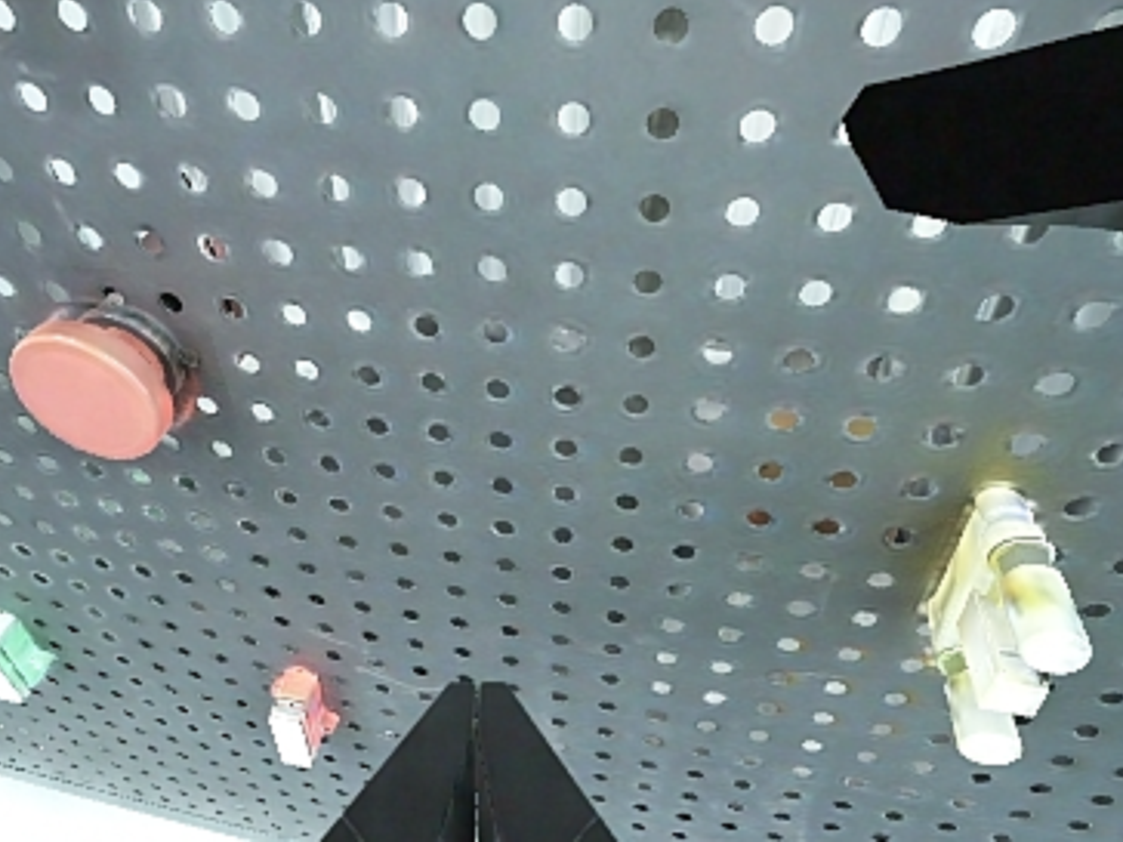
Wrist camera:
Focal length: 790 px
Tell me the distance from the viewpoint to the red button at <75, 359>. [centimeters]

I'd estimate 17.8 cm.

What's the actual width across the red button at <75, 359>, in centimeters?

3.7 cm, roughly.

